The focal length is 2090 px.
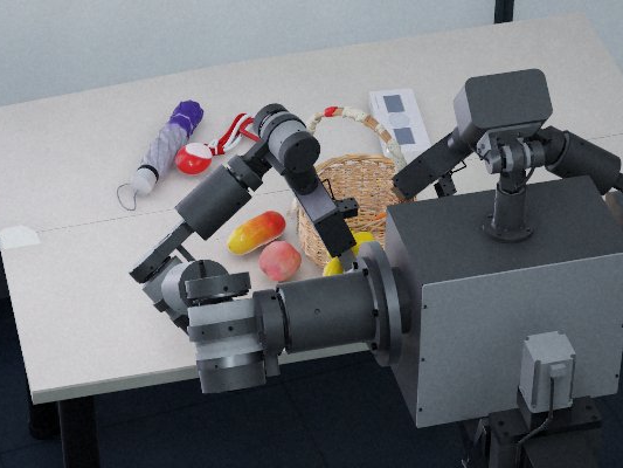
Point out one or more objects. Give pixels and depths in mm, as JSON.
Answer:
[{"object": "pink lumpy fruit", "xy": [281, 261], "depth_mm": 3301}]

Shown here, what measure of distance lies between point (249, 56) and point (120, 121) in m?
0.481

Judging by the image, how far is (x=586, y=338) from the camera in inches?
109.04

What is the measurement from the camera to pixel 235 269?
3.366 meters

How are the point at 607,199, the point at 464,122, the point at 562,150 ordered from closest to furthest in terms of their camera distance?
the point at 464,122, the point at 607,199, the point at 562,150

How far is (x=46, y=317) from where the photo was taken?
3271 millimetres

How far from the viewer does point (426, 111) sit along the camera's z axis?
3.720 meters

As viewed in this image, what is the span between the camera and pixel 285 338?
8.901 ft

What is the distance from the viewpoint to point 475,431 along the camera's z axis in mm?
2789

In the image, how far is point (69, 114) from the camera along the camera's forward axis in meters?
3.709

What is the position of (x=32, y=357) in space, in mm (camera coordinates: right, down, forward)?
(-427, 189, 3197)

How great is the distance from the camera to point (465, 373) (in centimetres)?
275.4

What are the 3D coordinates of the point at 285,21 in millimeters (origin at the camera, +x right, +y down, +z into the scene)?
(-50, -414, 4079)

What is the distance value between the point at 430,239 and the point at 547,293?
16.6 cm

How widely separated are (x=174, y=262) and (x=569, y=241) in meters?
0.594

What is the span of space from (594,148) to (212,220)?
57.7cm

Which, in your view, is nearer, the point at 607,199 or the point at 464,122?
the point at 464,122

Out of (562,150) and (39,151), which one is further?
(39,151)
